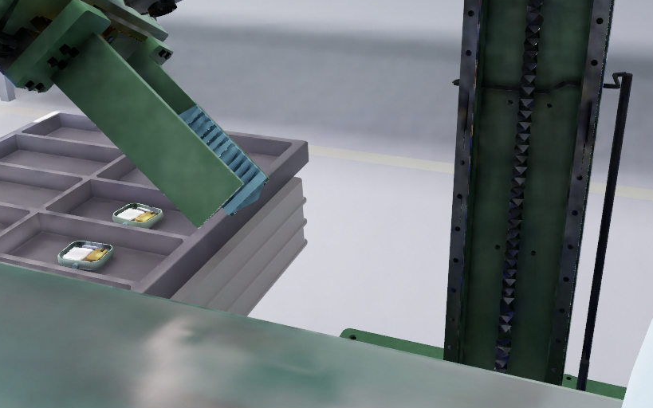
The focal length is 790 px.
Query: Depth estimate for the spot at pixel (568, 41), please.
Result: Approx. 31.2 inches
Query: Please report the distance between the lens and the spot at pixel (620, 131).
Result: Approx. 33.6 inches
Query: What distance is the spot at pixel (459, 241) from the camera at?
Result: Approx. 35.0 inches
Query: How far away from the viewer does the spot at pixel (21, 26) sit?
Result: Approx. 10.8 inches
